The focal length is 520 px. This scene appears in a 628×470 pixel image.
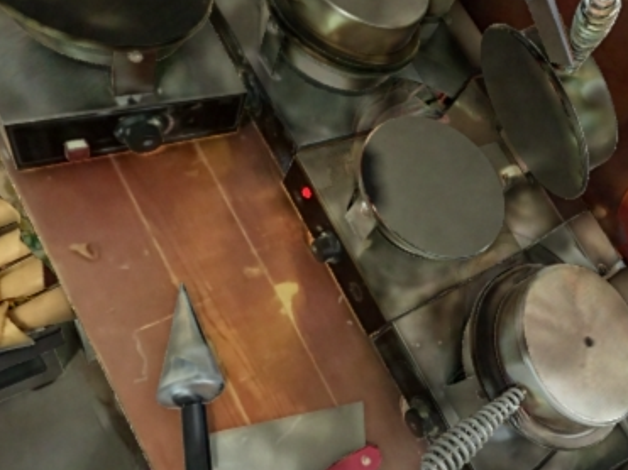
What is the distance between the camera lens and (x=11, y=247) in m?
0.90

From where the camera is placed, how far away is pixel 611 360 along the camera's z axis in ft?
1.61

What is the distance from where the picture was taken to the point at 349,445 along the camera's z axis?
2.153 feet

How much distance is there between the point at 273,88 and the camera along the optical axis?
2.421ft

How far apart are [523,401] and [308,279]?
347mm

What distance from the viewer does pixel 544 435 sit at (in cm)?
49.0

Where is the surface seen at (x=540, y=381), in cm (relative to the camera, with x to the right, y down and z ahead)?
(22.4, 14.4, 46.0)

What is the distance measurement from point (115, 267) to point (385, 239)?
312 mm

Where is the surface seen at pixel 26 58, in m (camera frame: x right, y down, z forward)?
(-0.277, -0.184, 0.663)

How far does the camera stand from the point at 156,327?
674 millimetres

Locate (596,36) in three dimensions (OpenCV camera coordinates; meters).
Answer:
(0.231, -0.162, 0.376)

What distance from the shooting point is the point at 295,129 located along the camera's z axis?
2.359 ft

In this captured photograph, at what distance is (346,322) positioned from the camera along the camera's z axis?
0.73 metres

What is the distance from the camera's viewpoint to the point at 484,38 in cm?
56.7

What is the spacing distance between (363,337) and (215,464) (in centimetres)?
23.1
